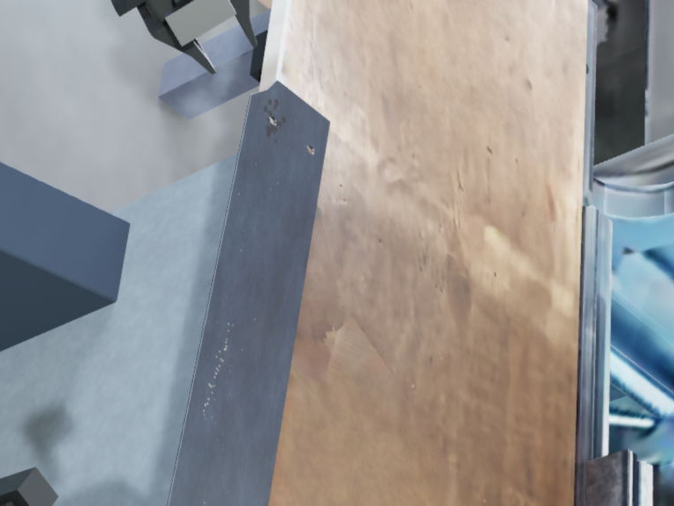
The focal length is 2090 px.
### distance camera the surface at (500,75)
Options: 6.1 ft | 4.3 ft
6.1 ft

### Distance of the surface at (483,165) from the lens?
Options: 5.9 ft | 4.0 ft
5.9 ft

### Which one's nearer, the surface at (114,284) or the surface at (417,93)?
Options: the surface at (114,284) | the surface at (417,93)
the surface at (417,93)

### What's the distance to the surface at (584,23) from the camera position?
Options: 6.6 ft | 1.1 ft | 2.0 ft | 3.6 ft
6.6 ft

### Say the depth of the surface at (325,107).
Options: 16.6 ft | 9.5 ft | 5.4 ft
5.4 ft

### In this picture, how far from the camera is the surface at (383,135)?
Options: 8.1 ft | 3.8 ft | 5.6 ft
5.6 ft

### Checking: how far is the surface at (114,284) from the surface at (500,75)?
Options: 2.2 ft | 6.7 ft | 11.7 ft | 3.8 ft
2.2 ft

